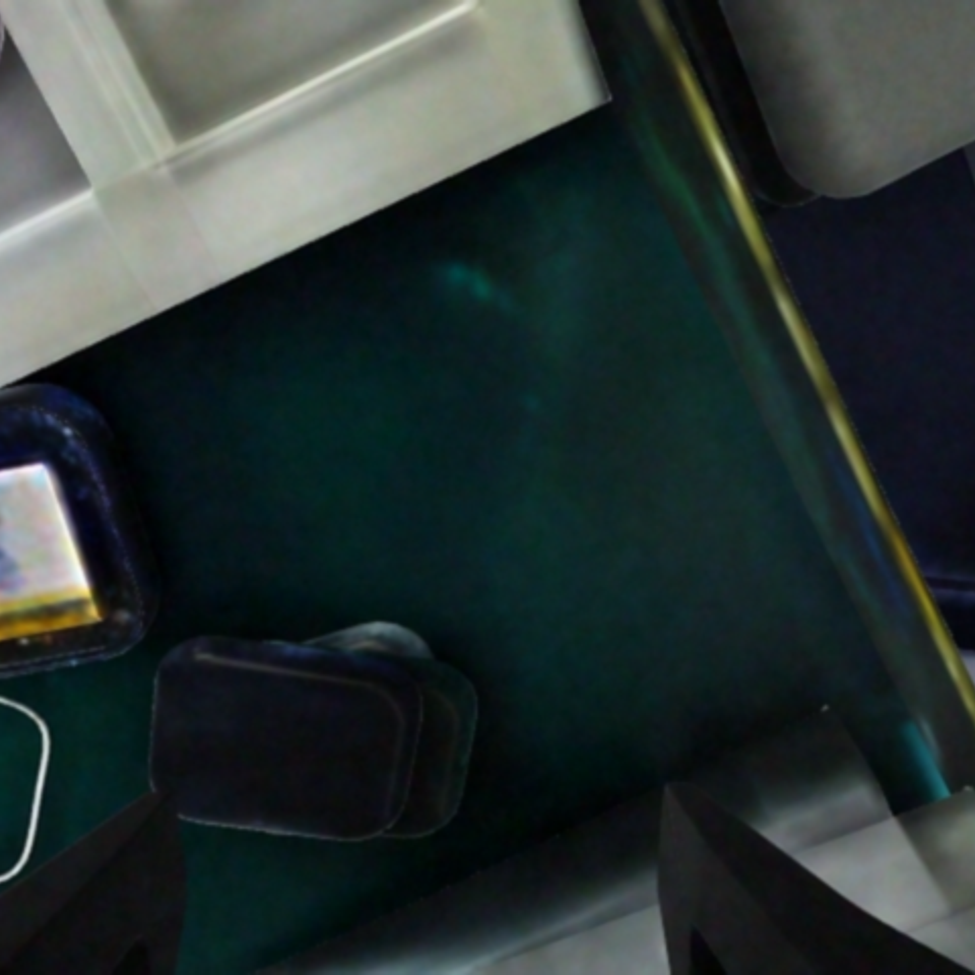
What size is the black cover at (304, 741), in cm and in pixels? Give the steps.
Actual size ≈ 4.5 cm
Endpoints: (152, 722), (414, 755)
Apparent size = √((414 - 152)² + (755 - 722)²) = 264 px
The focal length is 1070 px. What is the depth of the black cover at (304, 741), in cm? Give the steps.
Distance = focal length × actual size / apparent size = 1070 × 4.5 / 264 = 18.2 cm
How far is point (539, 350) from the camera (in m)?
0.172
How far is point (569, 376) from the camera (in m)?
0.174
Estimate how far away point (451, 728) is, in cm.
18.9
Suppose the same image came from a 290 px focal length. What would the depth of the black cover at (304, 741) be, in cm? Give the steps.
Distance = focal length × actual size / apparent size = 290 × 4.5 / 264 = 4.9 cm
